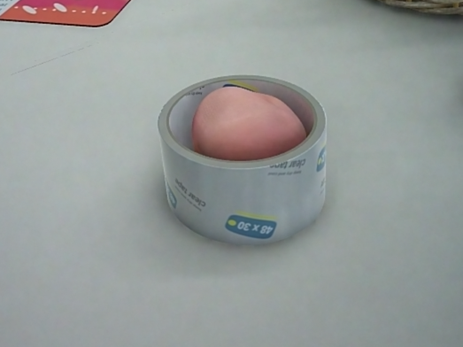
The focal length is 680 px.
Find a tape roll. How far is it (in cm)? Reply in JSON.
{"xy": [210, 188], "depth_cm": 32.5}
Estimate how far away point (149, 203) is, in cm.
37.3
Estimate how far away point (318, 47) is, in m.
0.503
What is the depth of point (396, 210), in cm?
35.0
